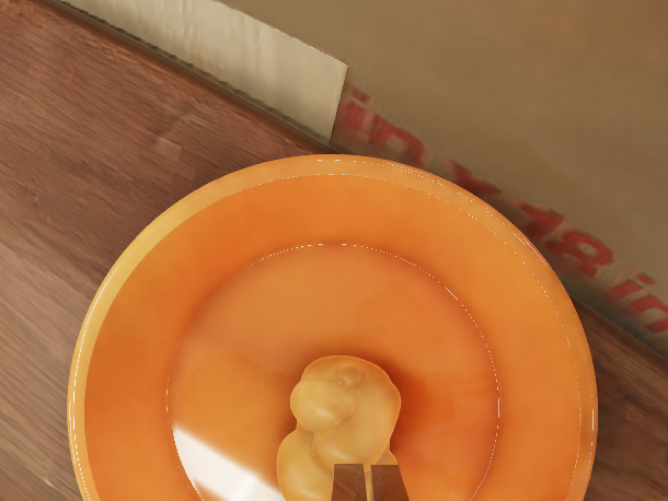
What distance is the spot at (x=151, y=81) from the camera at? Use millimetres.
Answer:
About 210 millimetres from the camera.
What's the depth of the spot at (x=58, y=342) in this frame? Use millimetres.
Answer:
I'd estimate 199 millimetres.
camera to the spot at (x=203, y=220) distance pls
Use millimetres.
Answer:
Approximately 167 millimetres.
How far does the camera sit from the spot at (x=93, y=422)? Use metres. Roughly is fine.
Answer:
Around 0.16 metres.
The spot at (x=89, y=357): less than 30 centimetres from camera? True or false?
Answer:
True.
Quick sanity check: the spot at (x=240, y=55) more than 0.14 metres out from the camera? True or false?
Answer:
True.
